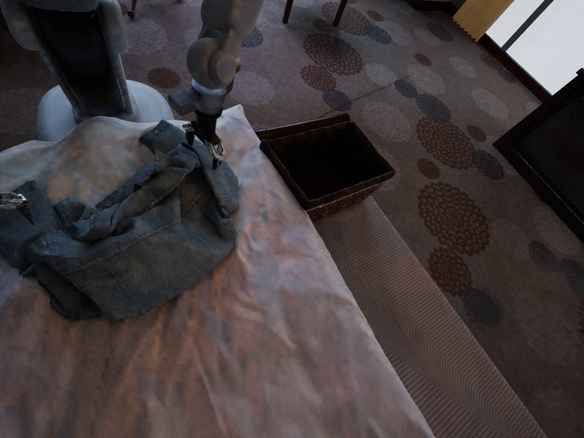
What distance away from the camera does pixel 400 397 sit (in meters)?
0.750

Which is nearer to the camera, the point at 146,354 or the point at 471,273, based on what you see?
the point at 146,354

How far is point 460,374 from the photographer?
1.021 m

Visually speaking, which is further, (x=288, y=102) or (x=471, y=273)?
(x=288, y=102)

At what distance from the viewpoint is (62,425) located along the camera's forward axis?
561mm

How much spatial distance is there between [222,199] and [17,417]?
23.37 inches

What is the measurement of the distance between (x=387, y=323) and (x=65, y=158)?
3.698 feet

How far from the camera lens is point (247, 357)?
69.7 cm

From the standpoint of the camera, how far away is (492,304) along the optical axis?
1.777 meters

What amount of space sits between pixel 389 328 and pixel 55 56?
135.4cm

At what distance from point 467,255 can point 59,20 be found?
2240mm

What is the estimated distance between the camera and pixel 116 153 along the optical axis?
2.827ft

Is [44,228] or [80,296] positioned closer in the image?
[80,296]

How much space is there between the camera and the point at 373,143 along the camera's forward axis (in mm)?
2189

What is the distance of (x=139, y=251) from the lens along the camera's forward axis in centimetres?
62.1

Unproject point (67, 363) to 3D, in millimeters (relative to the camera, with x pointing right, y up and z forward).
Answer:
(-469, -302, 605)

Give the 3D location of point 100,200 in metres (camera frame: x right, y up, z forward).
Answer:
(-0.522, 0.049, 0.792)

